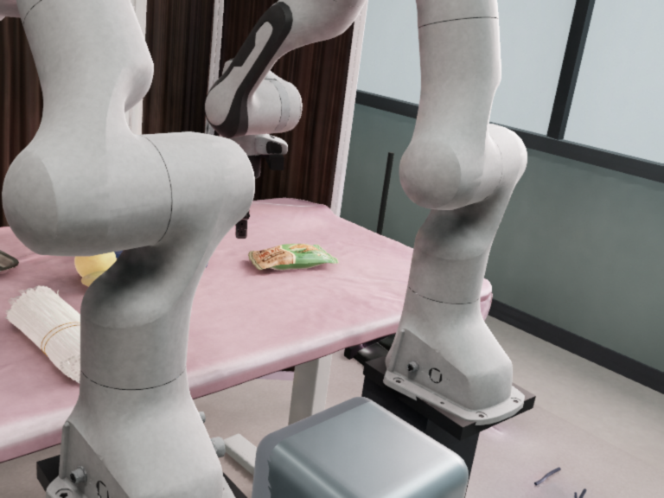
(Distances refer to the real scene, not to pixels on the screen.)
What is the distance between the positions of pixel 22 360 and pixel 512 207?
95.75 inches

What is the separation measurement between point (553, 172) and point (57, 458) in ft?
8.264

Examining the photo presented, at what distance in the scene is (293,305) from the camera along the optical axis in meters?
1.335

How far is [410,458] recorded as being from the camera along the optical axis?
877mm

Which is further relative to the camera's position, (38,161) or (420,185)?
(420,185)

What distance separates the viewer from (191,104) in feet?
6.364

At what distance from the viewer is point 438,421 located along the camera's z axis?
3.314ft

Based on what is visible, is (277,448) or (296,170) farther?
(296,170)

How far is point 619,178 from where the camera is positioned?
2752mm

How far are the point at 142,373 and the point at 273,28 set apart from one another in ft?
2.070

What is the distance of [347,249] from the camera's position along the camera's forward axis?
1.668 metres

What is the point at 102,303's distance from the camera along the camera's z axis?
70.4cm

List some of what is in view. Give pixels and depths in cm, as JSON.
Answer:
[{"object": "thin black pole", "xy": [381, 208], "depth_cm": 292.6}, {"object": "corn chips bag", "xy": [271, 259], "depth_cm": 146.9}]

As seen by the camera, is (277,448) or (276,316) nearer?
(277,448)

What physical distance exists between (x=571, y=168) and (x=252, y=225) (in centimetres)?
164.9

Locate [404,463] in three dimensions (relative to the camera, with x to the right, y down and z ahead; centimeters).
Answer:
(8.7, 26.0, 86.5)

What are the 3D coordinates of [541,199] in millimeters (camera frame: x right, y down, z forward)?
(880, -209, 3000)

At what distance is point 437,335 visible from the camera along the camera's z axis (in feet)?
3.398
